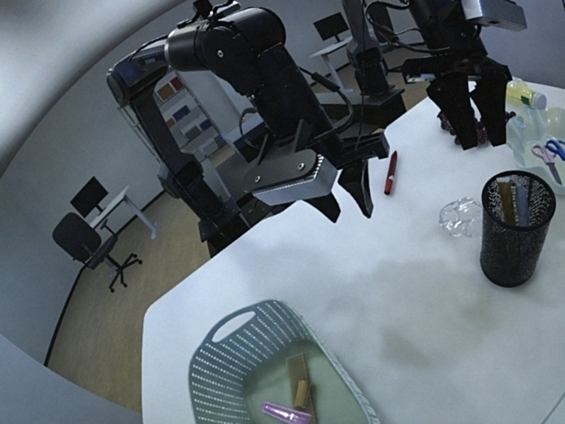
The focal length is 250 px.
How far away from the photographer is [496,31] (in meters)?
0.547

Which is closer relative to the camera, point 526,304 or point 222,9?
point 526,304

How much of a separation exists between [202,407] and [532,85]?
95.7cm

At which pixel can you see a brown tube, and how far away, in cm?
(510, 211), 19.2 cm

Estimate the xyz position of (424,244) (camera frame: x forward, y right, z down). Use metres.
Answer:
(0.317, 0.198, 0.045)

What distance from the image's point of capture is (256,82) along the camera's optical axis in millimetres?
193

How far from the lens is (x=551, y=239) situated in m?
0.192

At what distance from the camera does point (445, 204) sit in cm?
34.1

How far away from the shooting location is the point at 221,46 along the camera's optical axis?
0.175 m

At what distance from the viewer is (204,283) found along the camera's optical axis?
1.698 feet

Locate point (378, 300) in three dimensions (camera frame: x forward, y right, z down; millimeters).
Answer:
(296, 123, 113)

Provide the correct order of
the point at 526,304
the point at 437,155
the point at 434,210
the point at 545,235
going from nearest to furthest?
the point at 545,235
the point at 526,304
the point at 434,210
the point at 437,155

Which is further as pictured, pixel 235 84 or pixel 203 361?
pixel 203 361

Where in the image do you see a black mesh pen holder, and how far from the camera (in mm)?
[491, 260], 207 mm

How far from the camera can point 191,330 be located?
426mm

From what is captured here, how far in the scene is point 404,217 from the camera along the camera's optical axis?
37.2 centimetres

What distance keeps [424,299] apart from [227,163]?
3.774 ft

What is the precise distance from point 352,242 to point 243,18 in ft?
1.119

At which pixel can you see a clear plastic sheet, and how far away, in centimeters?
(461,212), 28.6 centimeters

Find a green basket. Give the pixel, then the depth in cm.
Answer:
[324, 377], 25.2 cm

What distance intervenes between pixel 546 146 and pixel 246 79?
1.594 feet
